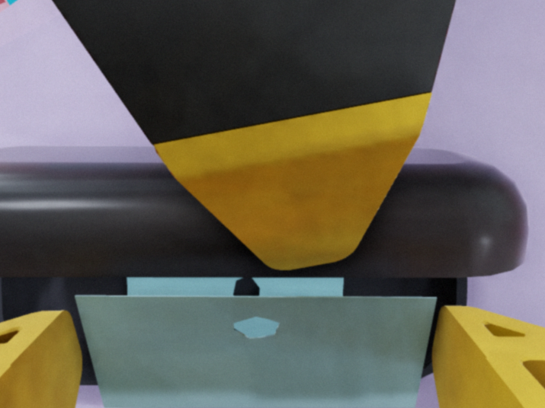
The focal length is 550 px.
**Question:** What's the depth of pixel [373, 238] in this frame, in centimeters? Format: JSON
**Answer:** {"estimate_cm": 10.1}

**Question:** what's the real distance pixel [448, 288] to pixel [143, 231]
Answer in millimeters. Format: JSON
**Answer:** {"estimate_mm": 96}

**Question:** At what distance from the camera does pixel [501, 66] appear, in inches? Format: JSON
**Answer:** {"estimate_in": 6.8}

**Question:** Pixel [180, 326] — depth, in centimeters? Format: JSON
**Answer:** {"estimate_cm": 9.5}

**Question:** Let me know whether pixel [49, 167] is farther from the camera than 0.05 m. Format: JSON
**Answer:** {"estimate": true}

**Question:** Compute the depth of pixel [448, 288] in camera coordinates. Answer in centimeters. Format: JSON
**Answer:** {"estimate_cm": 15.7}

